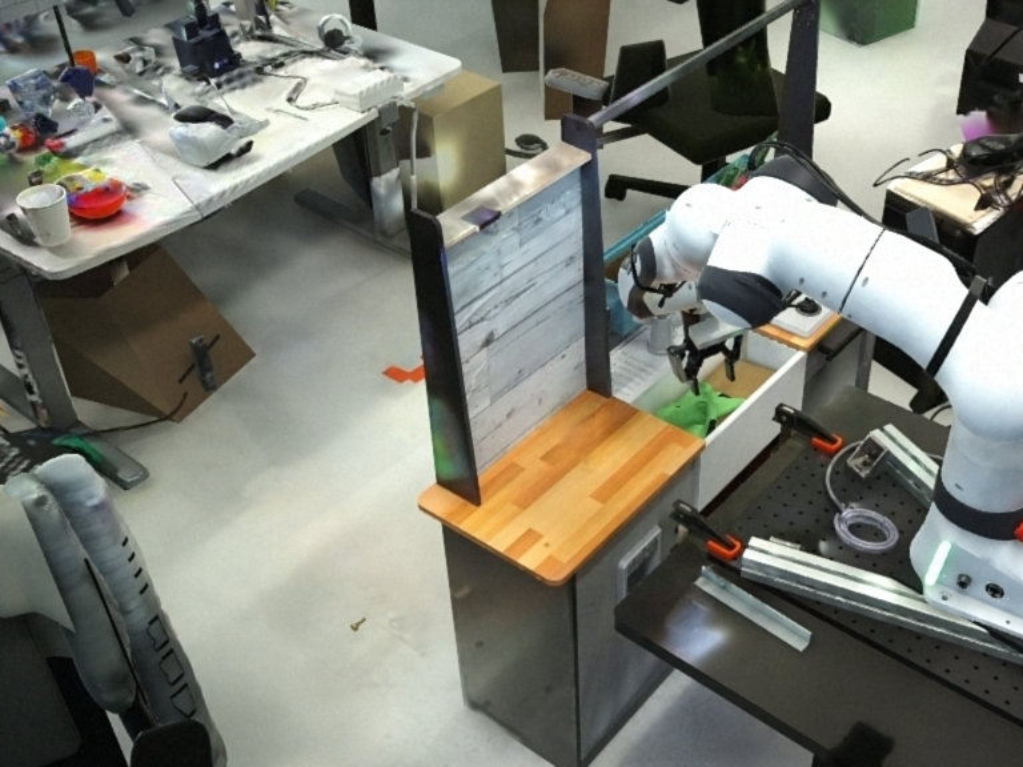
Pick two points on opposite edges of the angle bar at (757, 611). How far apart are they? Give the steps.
True size ≈ 16.8 cm
Edges: (701, 576), (808, 644)
Size in the image = √((808 − 701)² + (644 − 576)²) = 127 px
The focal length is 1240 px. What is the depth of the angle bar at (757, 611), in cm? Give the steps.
Distance = focal length × true size / size in the image = 1240 × 16.8 / 127 = 164.0 cm
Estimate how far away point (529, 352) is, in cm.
199.5
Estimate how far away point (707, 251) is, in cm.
154.5
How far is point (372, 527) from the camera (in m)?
2.707
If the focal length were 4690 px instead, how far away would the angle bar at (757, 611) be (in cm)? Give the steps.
Distance = focal length × true size / size in the image = 4690 × 16.8 / 127 = 620.4 cm
